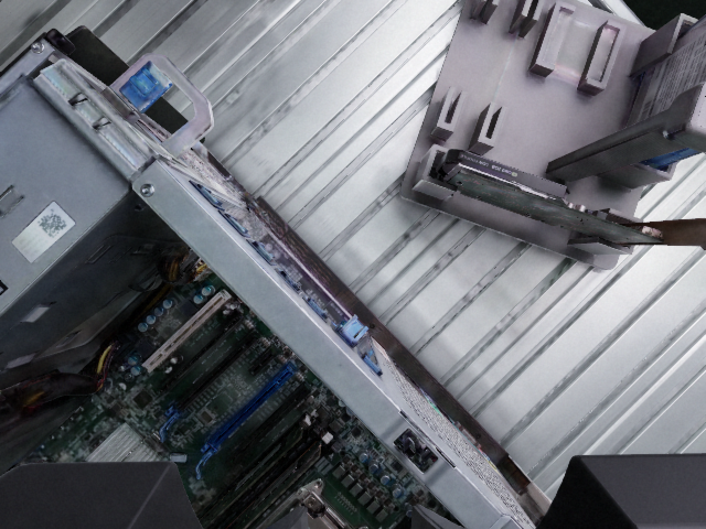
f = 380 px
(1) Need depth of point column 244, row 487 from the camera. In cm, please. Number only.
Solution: 28.7
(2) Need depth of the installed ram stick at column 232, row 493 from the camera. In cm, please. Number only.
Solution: 30.0
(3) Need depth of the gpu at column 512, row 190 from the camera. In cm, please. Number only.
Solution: 25.8
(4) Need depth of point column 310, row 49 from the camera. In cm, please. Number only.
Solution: 33.7
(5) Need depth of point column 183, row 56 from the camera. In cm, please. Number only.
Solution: 33.4
